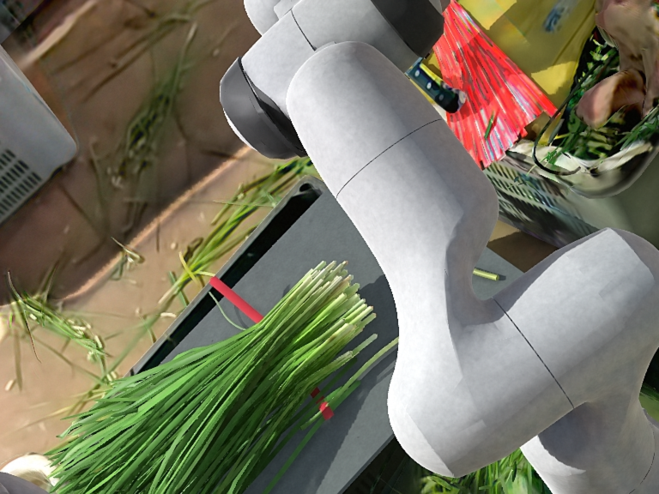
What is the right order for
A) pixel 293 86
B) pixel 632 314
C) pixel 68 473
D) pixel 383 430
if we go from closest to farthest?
1. pixel 632 314
2. pixel 293 86
3. pixel 383 430
4. pixel 68 473

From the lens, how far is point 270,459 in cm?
162.1

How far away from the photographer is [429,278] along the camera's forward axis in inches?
38.77

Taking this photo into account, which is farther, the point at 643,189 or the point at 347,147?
the point at 643,189

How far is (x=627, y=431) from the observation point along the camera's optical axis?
41.93 inches

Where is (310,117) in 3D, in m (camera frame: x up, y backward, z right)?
(0.104, -1.020, -0.015)

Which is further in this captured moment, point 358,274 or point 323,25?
point 358,274

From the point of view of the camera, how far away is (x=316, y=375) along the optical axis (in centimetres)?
161.3

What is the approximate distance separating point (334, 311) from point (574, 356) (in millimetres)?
702

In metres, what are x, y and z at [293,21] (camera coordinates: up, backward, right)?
(0.196, -1.107, -0.032)

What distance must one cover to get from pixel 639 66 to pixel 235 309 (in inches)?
25.21

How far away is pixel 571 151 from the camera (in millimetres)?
1626

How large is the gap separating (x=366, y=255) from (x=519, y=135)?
0.867 ft

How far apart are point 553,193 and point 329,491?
0.528m

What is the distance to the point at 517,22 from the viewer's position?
172.4 cm

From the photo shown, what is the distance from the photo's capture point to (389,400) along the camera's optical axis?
40.00 inches

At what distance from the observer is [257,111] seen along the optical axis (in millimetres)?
1093
